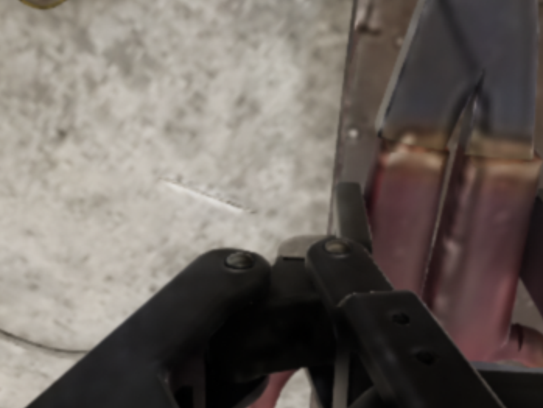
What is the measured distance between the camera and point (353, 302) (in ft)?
0.316

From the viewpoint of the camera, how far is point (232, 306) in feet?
0.353

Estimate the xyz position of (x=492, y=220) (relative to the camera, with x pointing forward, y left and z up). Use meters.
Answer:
(0.154, -0.052, -0.004)

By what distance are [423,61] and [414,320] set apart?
0.066 m

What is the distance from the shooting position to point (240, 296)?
10.9 centimetres

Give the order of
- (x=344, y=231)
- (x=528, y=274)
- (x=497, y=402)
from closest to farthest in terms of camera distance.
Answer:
(x=497, y=402)
(x=344, y=231)
(x=528, y=274)

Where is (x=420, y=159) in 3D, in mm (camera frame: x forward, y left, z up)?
(147, -34, 10)

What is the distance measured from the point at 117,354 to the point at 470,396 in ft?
0.154

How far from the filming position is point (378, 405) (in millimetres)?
85

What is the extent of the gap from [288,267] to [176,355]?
0.038 m

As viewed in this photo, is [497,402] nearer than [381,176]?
Yes

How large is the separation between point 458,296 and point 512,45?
0.208 ft

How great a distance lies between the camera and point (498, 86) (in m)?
0.140

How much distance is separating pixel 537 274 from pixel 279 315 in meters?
0.068

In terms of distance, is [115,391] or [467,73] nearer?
[115,391]

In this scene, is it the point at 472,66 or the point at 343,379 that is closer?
the point at 343,379

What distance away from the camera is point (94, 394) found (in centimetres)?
8.3

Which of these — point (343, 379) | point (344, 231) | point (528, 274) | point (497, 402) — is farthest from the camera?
point (528, 274)

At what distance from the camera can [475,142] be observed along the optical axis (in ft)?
0.481

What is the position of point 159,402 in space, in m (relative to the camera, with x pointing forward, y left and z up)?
(0.082, 0.014, -0.025)

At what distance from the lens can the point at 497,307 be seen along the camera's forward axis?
0.166m

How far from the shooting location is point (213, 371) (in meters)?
0.121
